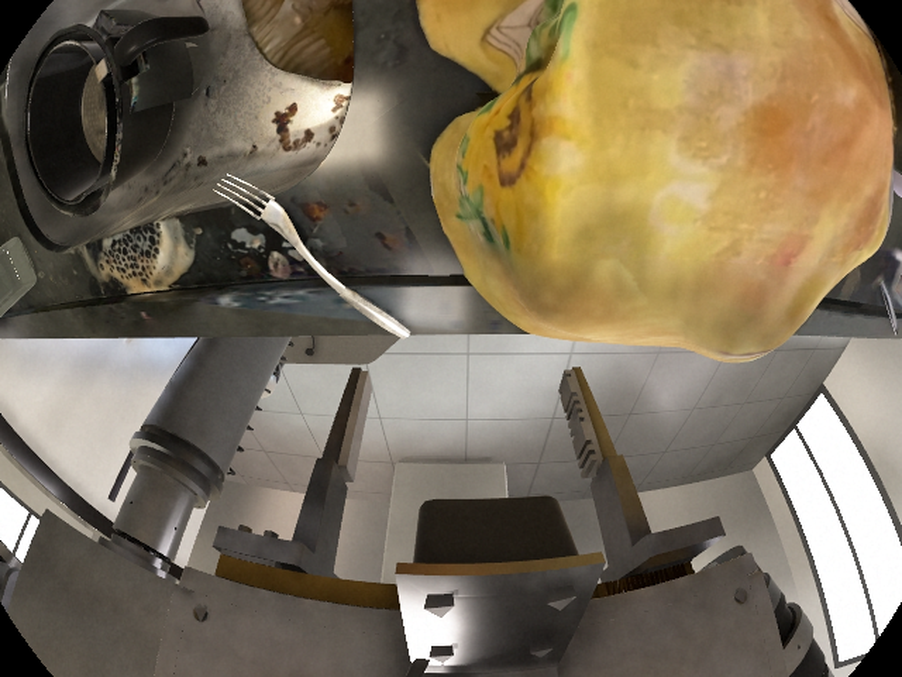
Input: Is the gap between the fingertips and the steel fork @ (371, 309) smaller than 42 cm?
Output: yes
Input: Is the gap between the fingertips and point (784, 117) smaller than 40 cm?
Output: yes
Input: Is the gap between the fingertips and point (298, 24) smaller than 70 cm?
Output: yes
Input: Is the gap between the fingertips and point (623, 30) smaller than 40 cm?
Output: yes
